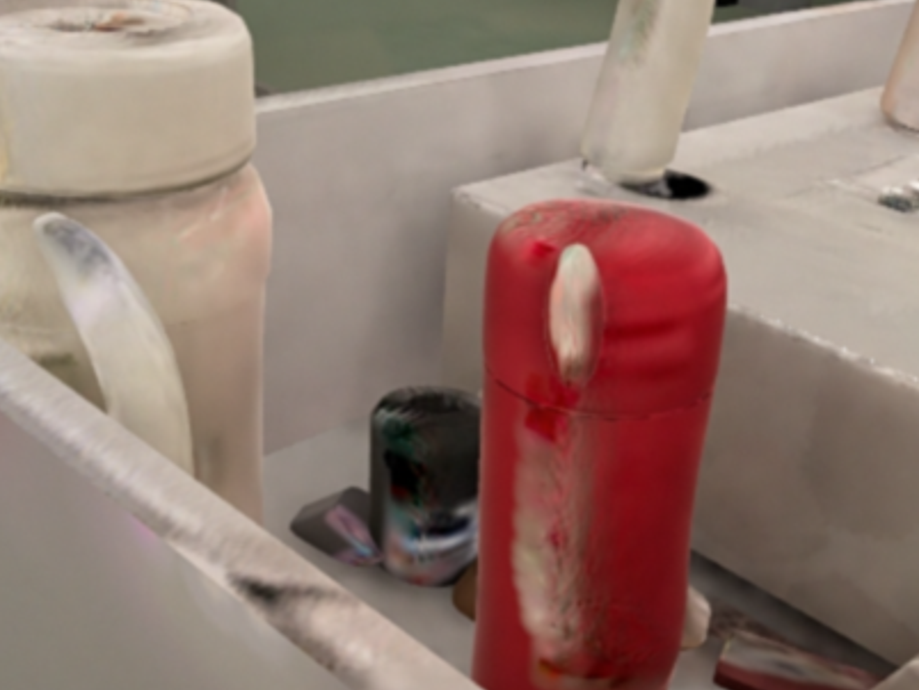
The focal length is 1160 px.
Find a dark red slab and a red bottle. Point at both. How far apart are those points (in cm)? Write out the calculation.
Dark red slab: pixel (757, 670), depth ≈ 41.8 cm
Red bottle: pixel (590, 627), depth ≈ 32.6 cm
Gap in the image plane ≈ 7.1 cm
Depth gap = 41.8 - 32.6 = 9.2 cm
Total distance = √(gap in the image plane² + depth gap²) = √(7.1² + 9.2²) = 11.6 cm
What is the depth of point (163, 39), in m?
0.302
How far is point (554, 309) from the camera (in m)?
0.279
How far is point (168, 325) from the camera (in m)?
0.332
